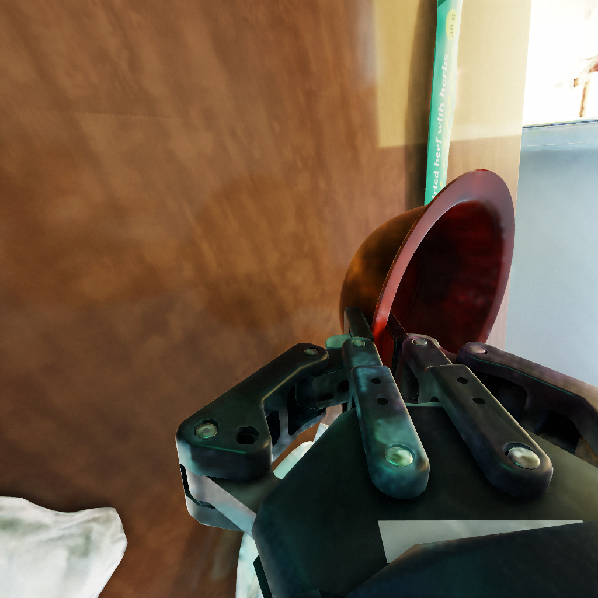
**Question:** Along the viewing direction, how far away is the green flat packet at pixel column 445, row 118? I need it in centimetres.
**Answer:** approx. 26.8 centimetres

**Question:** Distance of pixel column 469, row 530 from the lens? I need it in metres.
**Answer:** approx. 0.060 metres

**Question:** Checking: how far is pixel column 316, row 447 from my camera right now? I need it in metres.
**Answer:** approx. 0.082 metres

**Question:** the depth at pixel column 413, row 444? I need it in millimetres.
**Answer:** approx. 72 millimetres

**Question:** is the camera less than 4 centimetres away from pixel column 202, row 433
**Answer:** no

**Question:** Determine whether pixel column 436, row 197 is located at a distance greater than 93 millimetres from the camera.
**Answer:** yes

